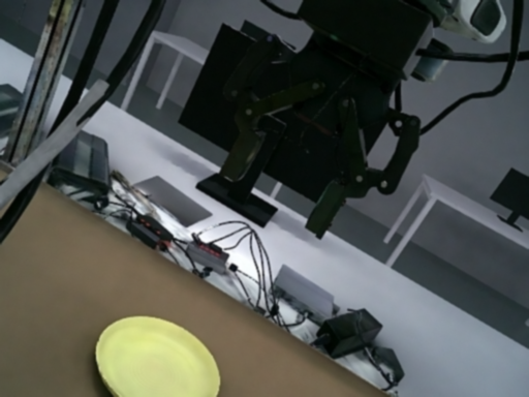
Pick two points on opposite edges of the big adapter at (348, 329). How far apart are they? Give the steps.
Actual span ≈ 7.1 cm
Opposite edges: (343, 314), (355, 346)
Apparent span = √((355 - 343)² + (346 - 314)²) = 34 px
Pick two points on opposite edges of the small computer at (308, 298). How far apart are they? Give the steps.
Actual span ≈ 15.0 cm
Opposite edges: (275, 277), (331, 314)
Apparent span = √((331 - 275)² + (314 - 277)²) = 67 px
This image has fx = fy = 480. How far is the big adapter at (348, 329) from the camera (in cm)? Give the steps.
Depth = focal length × actual span / apparent span = 480 × 7.1 / 34 = 100.2 cm
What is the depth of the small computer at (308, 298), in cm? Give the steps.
Depth = focal length × actual span / apparent span = 480 × 15.0 / 67 = 107.5 cm
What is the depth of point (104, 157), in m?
1.19
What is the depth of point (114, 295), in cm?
80.2
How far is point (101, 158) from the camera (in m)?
1.18
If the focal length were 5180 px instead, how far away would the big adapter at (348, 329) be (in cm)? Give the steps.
Depth = focal length × actual span / apparent span = 5180 × 7.1 / 34 = 1081.7 cm
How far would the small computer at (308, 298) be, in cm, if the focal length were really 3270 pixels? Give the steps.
Depth = focal length × actual span / apparent span = 3270 × 15.0 / 67 = 732.1 cm
